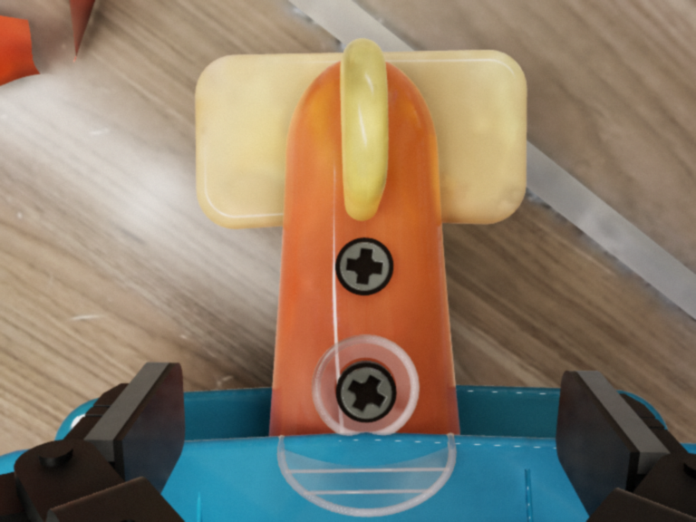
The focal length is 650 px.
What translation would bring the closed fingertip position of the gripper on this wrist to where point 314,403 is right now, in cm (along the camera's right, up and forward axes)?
(-1.5, -1.2, 4.4)

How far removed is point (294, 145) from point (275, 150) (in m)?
0.018

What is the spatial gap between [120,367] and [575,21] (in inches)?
10.49

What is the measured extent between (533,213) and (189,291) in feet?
0.547

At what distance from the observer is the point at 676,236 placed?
0.308m

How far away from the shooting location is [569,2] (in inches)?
11.20

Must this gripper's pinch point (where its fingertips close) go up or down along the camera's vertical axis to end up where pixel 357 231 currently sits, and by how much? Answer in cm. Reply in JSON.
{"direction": "up", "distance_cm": 4.0}

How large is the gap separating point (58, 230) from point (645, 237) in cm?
27.6

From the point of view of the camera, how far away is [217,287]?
12.28 inches

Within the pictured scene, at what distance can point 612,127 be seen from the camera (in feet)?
0.972

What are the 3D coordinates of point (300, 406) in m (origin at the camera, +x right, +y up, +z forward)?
(-0.015, -0.045, 0.201)

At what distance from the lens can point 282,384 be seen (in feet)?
0.683

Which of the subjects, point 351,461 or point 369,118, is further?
point 351,461

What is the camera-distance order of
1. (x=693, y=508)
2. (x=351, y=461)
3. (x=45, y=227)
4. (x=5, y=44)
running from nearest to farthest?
1. (x=693, y=508)
2. (x=351, y=461)
3. (x=5, y=44)
4. (x=45, y=227)

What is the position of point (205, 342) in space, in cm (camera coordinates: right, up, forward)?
(-7.0, -4.0, 31.8)

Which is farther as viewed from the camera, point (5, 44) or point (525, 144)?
point (5, 44)

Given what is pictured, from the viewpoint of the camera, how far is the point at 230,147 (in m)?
0.222

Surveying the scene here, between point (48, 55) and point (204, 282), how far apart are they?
0.399 feet

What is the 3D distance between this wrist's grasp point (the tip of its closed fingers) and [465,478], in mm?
54

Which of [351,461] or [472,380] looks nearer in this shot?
[351,461]

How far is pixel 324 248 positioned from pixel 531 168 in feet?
0.469

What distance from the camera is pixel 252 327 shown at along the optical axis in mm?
316

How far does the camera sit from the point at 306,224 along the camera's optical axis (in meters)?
0.201

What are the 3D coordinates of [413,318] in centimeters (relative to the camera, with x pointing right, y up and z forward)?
(2.0, -1.8, 19.8)

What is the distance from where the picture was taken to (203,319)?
315 millimetres

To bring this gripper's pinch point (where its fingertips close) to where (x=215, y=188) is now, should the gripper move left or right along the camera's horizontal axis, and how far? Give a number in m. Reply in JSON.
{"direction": "left", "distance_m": 0.050}

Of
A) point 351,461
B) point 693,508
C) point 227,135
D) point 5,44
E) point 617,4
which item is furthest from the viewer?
point 617,4
